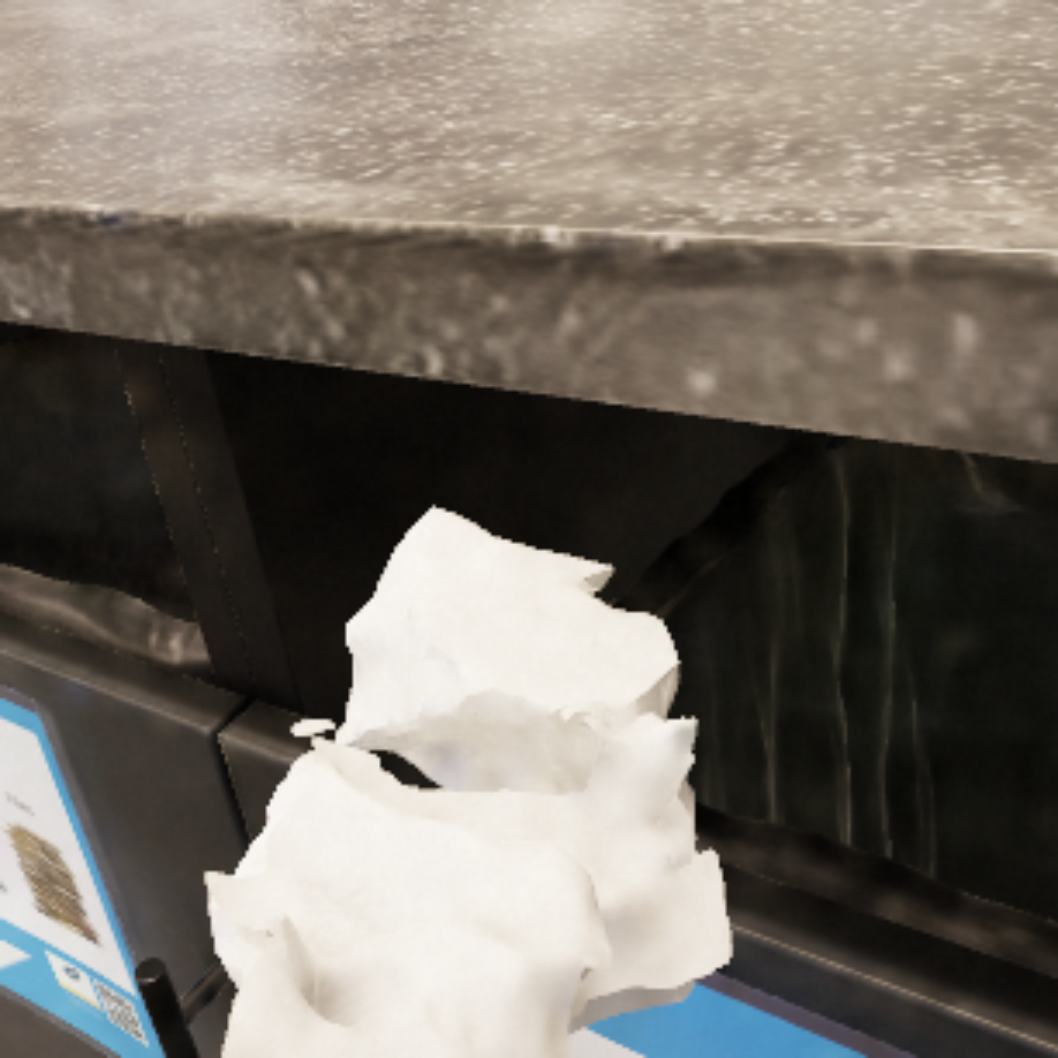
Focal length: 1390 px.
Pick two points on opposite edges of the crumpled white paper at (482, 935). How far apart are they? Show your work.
Physical span ≈ 6.4 cm
Edge pixels: (270, 818), (620, 1012)
Span in pixels = √((620 - 270)² + (1012 - 818)²) = 400 px
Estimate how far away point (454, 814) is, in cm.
23.4
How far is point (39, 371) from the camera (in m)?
0.849
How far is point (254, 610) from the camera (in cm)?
43.3
